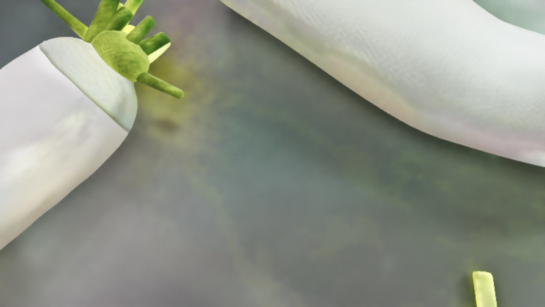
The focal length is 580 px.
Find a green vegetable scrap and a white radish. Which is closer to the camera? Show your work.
Green vegetable scrap: pixel (481, 280), depth ≈ 27.4 cm
White radish: pixel (53, 126), depth ≈ 24.1 cm
Compare the depths: 24.1 < 27.4
Closer: white radish
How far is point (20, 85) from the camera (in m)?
0.24
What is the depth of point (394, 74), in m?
0.26
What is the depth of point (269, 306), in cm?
27.9
